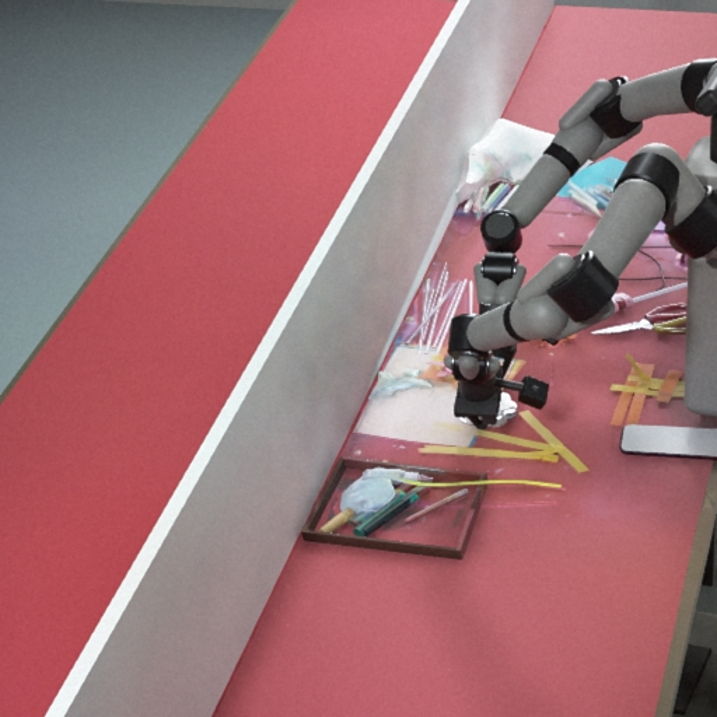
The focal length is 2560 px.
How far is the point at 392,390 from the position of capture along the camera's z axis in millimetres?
4193

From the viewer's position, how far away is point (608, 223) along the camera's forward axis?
365.4cm

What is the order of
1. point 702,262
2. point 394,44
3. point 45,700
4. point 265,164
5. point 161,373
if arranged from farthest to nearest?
1. point 394,44
2. point 265,164
3. point 161,373
4. point 702,262
5. point 45,700

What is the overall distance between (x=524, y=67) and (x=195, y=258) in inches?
43.25

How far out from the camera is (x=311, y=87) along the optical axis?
17.690 ft

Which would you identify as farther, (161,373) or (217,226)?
(217,226)

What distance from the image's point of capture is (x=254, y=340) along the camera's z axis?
172.48 inches

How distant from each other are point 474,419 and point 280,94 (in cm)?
150.7

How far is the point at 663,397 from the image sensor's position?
4144 mm

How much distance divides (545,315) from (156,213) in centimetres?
140.4

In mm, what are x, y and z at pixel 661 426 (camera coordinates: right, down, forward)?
(481, 108, 4052)

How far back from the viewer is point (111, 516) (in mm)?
3889

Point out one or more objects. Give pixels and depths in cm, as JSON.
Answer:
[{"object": "brown tray", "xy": [336, 538], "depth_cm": 378.3}, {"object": "pale card", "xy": [408, 425], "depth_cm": 409.9}]

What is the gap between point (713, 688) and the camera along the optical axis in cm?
434.9

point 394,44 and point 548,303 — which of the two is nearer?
point 548,303

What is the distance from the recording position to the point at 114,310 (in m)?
4.50

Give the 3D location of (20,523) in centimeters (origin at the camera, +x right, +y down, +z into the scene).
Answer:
(-51.3, 25.0, 388.1)

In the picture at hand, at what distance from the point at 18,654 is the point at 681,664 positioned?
3.016ft
